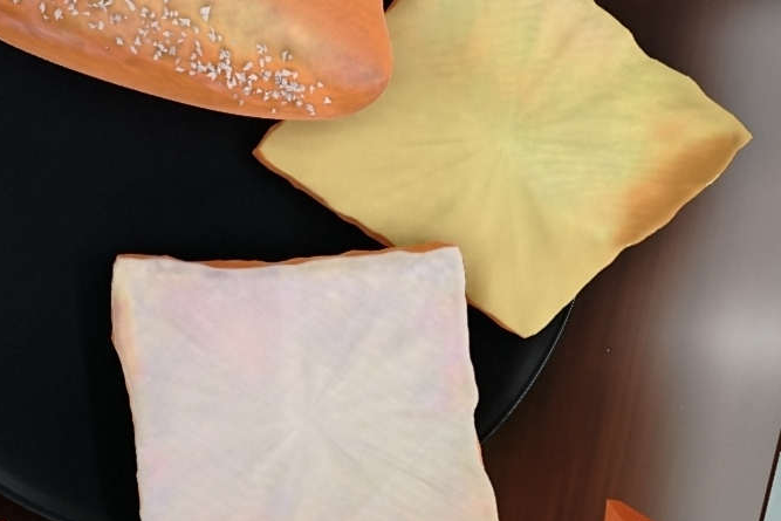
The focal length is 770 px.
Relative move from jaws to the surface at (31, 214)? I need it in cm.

9.1 left, then 6.3 up, then 8.6 forward

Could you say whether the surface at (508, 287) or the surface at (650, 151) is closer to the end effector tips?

surface at (508, 287)

